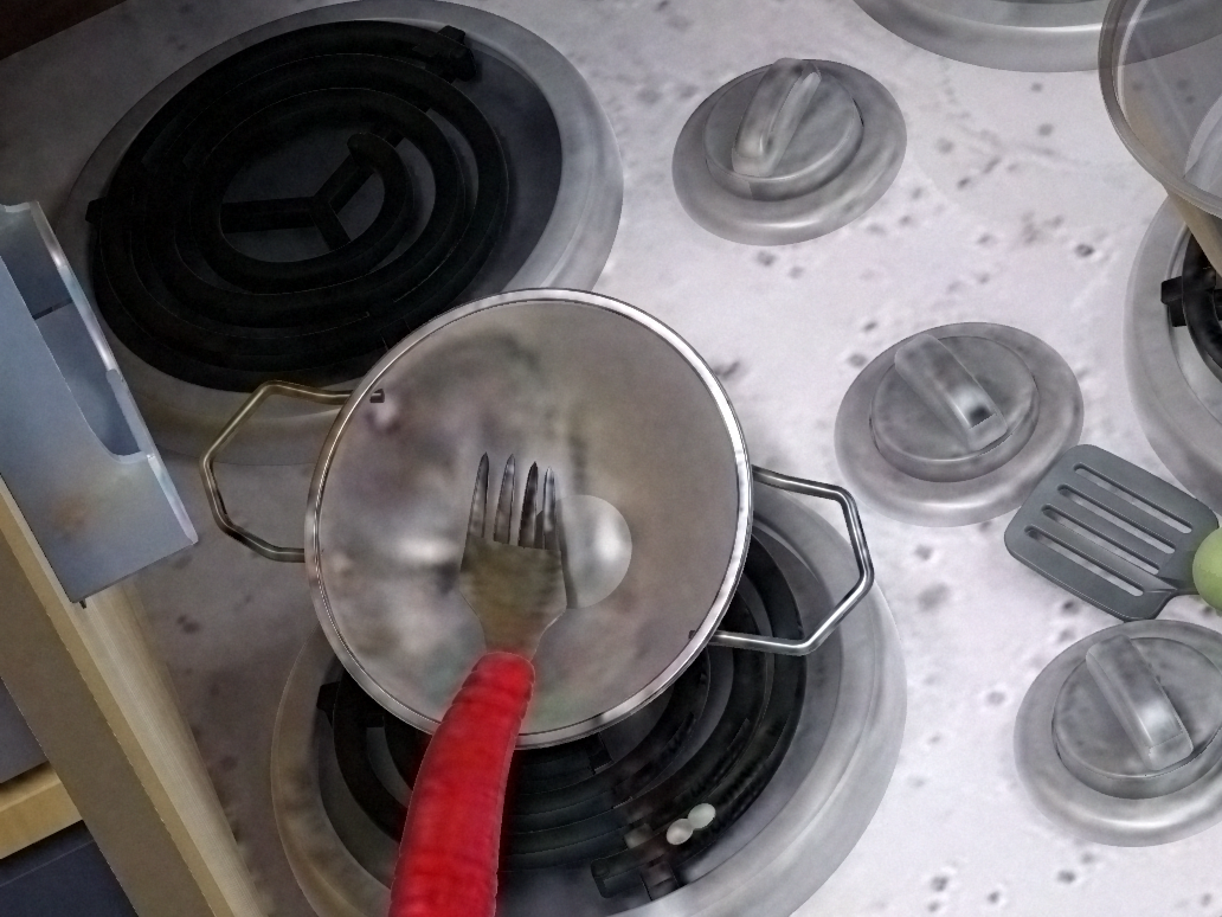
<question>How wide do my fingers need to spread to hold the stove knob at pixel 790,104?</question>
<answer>About 36 millimetres.</answer>
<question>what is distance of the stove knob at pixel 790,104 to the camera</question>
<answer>Roughly 1122 millimetres.</answer>
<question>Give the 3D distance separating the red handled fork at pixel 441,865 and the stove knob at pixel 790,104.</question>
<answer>It comes to 228 millimetres.</answer>
